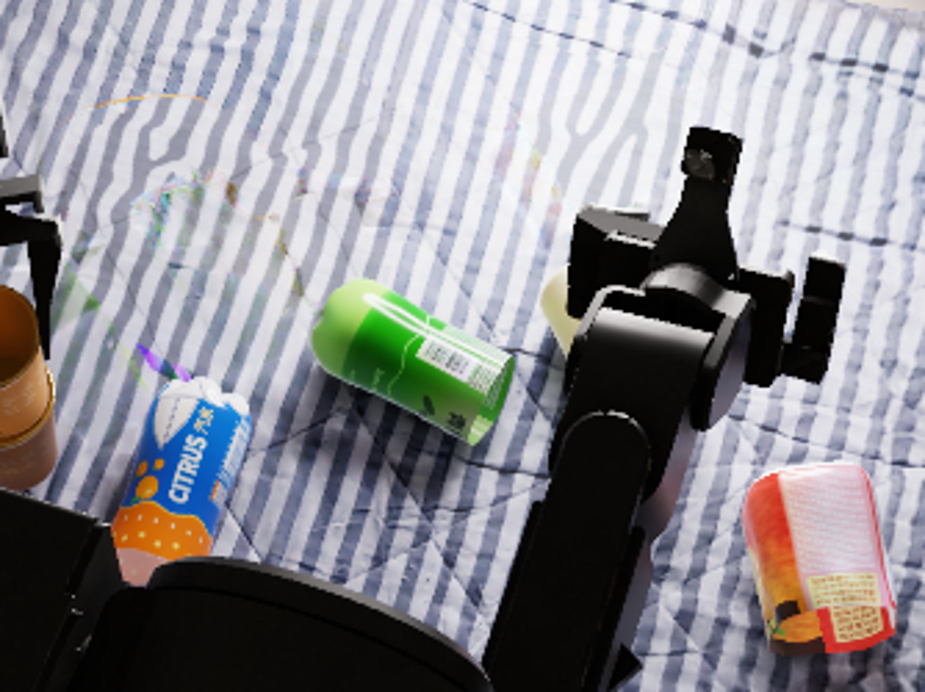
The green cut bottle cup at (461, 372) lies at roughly 151 cm from the camera.
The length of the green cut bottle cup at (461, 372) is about 13 cm.
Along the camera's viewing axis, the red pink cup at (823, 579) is 142 cm out.
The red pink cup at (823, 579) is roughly 8 cm across.
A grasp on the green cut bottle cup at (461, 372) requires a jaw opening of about 6 cm.
